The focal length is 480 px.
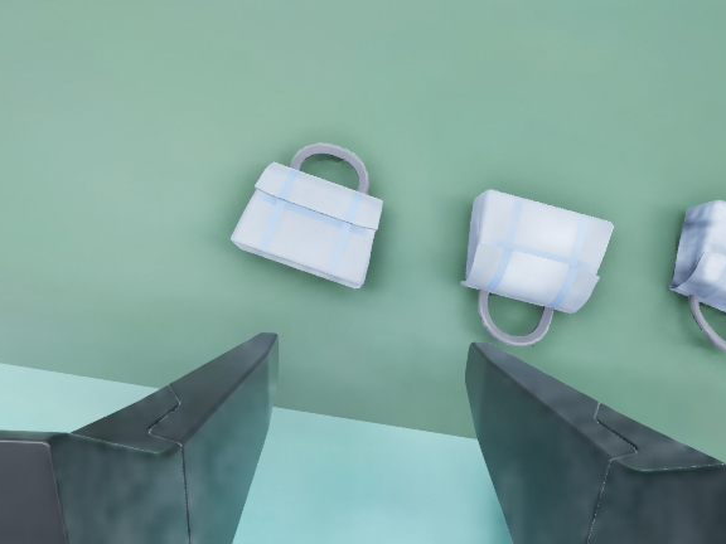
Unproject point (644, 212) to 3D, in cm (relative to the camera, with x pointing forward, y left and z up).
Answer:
(18.6, -10.7, 2.3)

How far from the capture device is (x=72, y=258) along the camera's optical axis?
0.169m

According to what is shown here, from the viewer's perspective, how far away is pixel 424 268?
0.178m

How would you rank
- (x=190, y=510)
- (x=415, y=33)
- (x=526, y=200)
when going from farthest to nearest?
1. (x=415, y=33)
2. (x=526, y=200)
3. (x=190, y=510)

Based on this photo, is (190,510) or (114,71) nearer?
(190,510)

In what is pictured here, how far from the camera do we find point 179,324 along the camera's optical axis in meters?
0.169

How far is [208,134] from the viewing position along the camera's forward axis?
17.7 cm

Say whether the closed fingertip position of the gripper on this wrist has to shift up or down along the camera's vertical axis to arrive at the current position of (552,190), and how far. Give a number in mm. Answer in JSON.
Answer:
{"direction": "up", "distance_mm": 51}

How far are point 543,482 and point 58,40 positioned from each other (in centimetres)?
20.9

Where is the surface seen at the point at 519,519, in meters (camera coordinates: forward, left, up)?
(0.084, -0.027, -0.043)

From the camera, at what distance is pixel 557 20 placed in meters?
0.191

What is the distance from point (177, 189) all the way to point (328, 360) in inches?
3.25

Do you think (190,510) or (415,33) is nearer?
(190,510)

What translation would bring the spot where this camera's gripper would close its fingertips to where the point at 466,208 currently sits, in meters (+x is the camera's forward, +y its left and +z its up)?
(0.068, -0.036, 0.044)

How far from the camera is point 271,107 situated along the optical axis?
179 millimetres

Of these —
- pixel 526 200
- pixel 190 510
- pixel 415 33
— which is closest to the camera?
pixel 190 510

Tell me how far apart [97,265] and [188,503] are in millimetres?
132

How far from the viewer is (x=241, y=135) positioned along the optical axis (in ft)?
0.582

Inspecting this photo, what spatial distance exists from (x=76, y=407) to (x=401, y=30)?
0.592 ft

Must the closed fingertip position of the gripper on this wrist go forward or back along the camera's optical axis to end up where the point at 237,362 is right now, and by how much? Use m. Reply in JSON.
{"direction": "back", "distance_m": 0.025}

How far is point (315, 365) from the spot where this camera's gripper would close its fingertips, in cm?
6.3

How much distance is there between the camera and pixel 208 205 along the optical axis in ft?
0.571

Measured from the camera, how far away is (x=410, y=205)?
7.07 inches

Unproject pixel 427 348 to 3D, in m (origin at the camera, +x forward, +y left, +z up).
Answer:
(0.175, -0.023, -0.028)

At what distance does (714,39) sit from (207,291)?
22.1cm

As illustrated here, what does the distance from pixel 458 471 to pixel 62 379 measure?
141 millimetres

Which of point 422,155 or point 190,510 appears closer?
point 190,510
